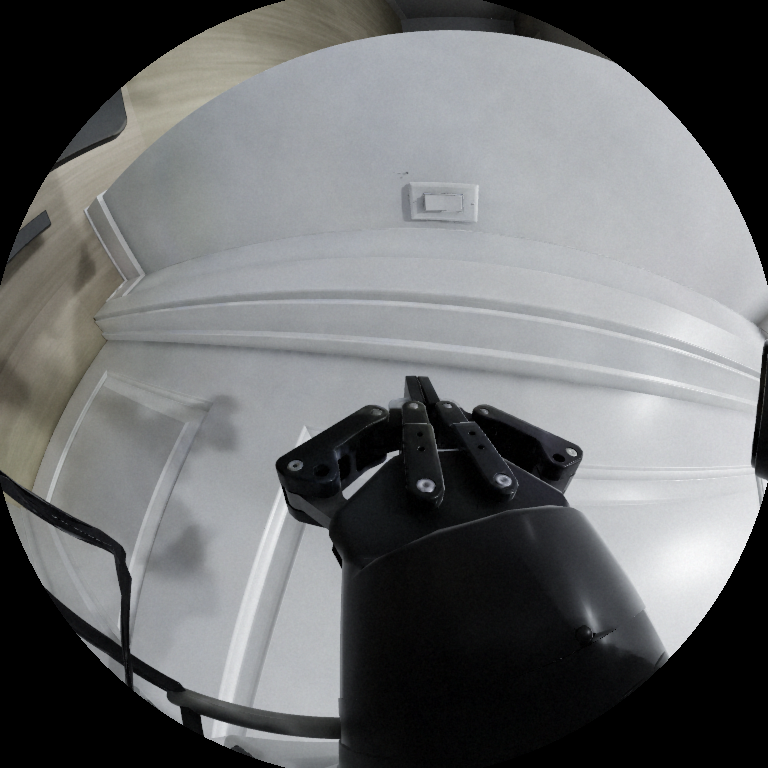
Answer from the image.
Q: How far is the fingertip position from the surface at x=246, y=324?
1: 35.2 centimetres
2: 7.4 centimetres
3: 16.2 centimetres
4: 3.4 centimetres
A: 1
Q: How far is the fingertip position from the surface at x=613, y=293?
1: 57.4 centimetres
2: 33.1 centimetres
3: 19.1 centimetres
A: 2
Q: How far is the fingertip position from the surface at x=601, y=421?
1: 18.5 centimetres
2: 11.9 centimetres
3: 44.8 centimetres
4: 28.8 centimetres
A: 4
